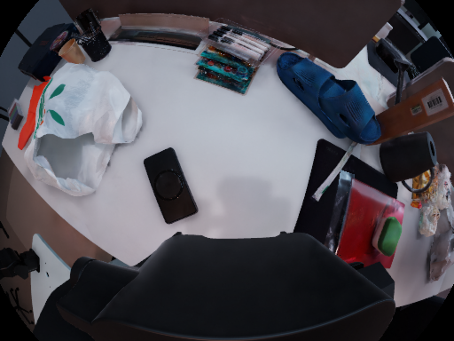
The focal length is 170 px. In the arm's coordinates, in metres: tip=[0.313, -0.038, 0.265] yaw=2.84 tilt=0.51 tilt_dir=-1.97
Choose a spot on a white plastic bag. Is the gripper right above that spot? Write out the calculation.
White plastic bag: at (92, 106)
Going straight down, the gripper lands at: (223, 215)
Error right in the picture ≈ -0.298 m
Error up in the picture ≈ 0.223 m
Picture right, in the arm's axes = (cos(yaw), sin(yaw)) = (cos(2.84), sin(2.84)) = (-0.955, 0.297)
Picture up, in the arm's axes = (-sin(yaw), cos(yaw)) = (-0.297, -0.955)
Move = error right · picture right + error up · picture up = -0.298 · (-0.955, 0.297) + 0.223 · (-0.297, -0.955) = (0.218, -0.301) m
Target = tip + move = (0.313, -0.038) + (0.218, -0.301) = (0.531, -0.339) m
Distance to move = √(0.218² + (-0.301)²) = 0.372 m
Lined up (within 0.02 m)? 0.372 ≥ 0.02, so no
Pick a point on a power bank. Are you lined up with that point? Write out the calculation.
Power bank: at (170, 206)
Going straight down, the gripper lands at: (223, 215)
Error right in the picture ≈ -0.102 m
Error up in the picture ≈ 0.017 m
Picture right, in the arm's axes = (cos(yaw), sin(yaw)) = (cos(2.84), sin(2.84)) = (-0.955, 0.297)
Picture up, in the arm's axes = (-sin(yaw), cos(yaw)) = (-0.297, -0.955)
Move = error right · picture right + error up · picture up = -0.102 · (-0.955, 0.297) + 0.017 · (-0.297, -0.955) = (0.092, -0.047) m
Target = tip + move = (0.313, -0.038) + (0.092, -0.047) = (0.405, -0.085) m
Distance to move = √(0.092² + (-0.047)²) = 0.103 m
Lined up (within 0.02 m)? 0.103 ≥ 0.02, so no
